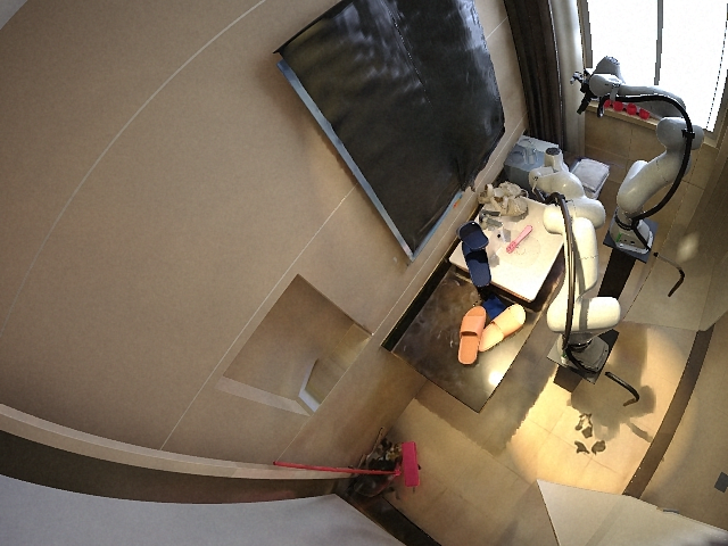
Distance (the blue slipper @ (x=481, y=267), the towel @ (x=589, y=173)): 0.8 m
the pink rectangular block @ (x=408, y=469) camera range: 1.8 m
front-most of the orange slipper @ (x=470, y=344), the black rectangular panel @ (x=411, y=140): the black rectangular panel
the towel @ (x=589, y=173) z-depth: 1.5 m
the blue slipper @ (x=481, y=267) depth (from camera): 1.4 m
sensor-to-pixel (x=242, y=490) distance: 1.2 m
pixel (x=364, y=269) depth from viewpoint: 1.3 m
